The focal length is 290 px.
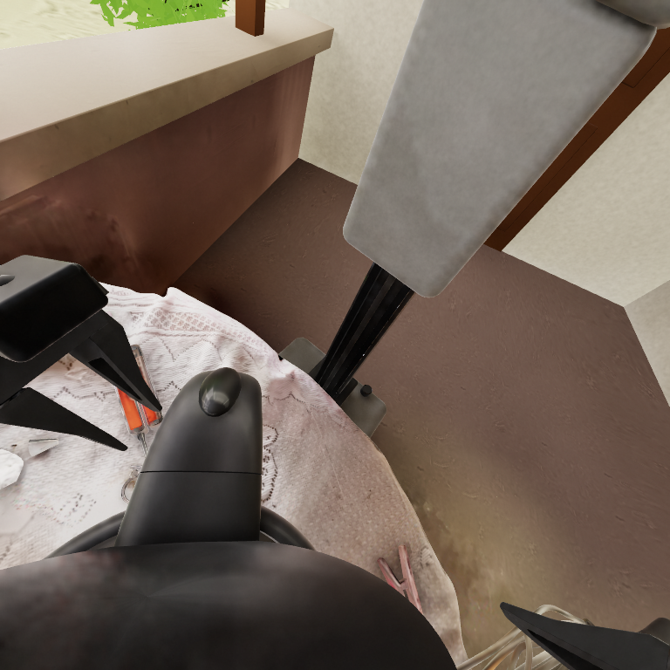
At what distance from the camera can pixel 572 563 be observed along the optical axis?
118.3 cm

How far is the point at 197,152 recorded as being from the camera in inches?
45.93

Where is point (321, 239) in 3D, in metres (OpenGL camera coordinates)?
(-0.087, 0.618, -1.881)

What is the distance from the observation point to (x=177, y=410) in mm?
110

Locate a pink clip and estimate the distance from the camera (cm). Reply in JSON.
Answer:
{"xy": [413, 593], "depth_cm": 29.0}

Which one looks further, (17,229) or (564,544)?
(564,544)

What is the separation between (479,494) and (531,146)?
4.490 feet

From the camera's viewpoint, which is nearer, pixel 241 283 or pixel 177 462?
pixel 177 462

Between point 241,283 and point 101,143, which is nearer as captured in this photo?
point 101,143

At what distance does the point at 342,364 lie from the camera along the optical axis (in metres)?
0.845

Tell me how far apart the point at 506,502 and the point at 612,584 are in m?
0.496

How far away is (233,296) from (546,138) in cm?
138.4

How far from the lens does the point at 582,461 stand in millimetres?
1481

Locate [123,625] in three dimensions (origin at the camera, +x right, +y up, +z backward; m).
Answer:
(-0.032, -0.044, -0.044)

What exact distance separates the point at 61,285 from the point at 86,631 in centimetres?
12.5

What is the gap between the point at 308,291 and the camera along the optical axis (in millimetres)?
1599

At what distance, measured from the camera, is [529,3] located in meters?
0.205

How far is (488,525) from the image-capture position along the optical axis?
3.846 ft
